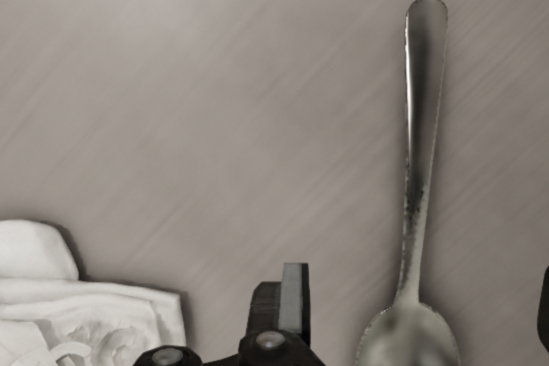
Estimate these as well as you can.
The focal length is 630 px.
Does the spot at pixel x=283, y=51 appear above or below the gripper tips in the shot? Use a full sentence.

The spot at pixel x=283, y=51 appears above the gripper tips in the shot.

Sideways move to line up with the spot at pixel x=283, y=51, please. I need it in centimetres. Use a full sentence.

Centering the tool tip on the spot at pixel x=283, y=51 calls for a sideways translation of 3.7 centimetres to the left.

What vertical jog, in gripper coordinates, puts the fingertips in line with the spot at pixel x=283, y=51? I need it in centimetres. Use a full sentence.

The gripper's vertical error to the spot at pixel x=283, y=51, expressed in its own frame, is 5.4 centimetres up.

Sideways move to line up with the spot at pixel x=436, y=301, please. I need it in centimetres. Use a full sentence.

Centering the tool tip on the spot at pixel x=436, y=301 calls for a sideways translation of 2.3 centimetres to the right.

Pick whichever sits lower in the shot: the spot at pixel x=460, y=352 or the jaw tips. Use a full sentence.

The spot at pixel x=460, y=352 is lower in the shot.

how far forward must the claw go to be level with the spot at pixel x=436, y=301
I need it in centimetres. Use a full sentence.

Measured along the approach axis, the fingertips are short of the spot at pixel x=436, y=301 by 7.1 centimetres.

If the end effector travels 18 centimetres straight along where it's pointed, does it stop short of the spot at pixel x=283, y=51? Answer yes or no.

No.

